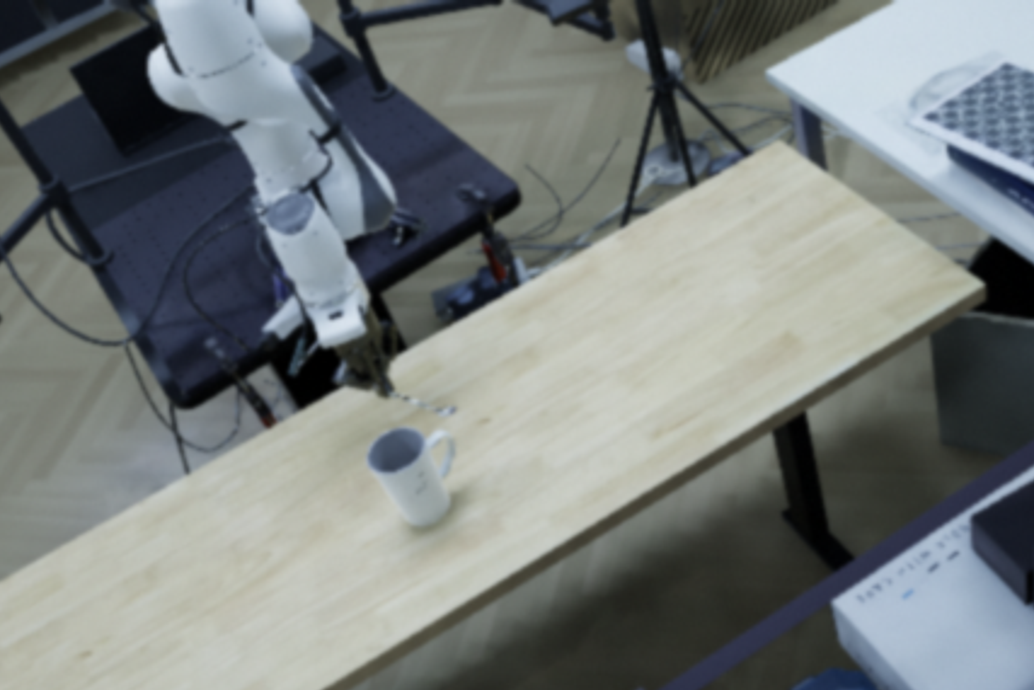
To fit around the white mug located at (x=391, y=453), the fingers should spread 0.11 m.
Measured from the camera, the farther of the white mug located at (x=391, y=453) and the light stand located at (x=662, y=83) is the light stand.
